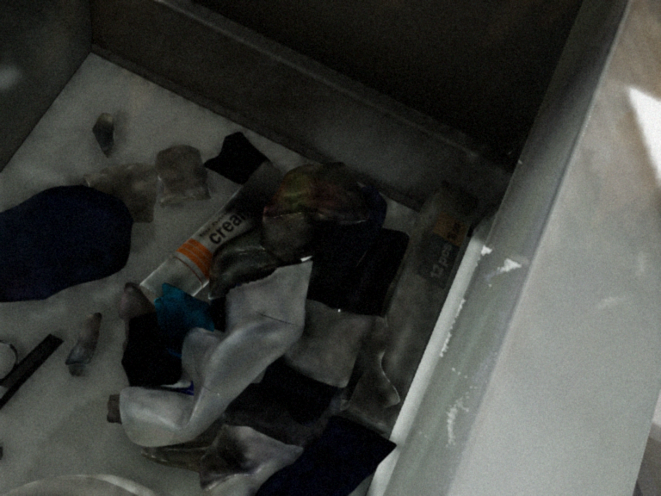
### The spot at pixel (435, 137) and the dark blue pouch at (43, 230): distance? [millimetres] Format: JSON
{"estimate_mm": 263}

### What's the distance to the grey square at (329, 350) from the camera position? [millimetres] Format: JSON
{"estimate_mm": 361}

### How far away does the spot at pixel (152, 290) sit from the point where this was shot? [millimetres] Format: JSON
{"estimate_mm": 406}

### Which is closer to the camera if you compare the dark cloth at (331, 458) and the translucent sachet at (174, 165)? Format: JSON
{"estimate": "dark cloth"}

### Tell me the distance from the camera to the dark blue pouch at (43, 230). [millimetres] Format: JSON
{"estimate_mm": 410}

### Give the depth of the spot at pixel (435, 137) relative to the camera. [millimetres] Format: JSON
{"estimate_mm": 431}

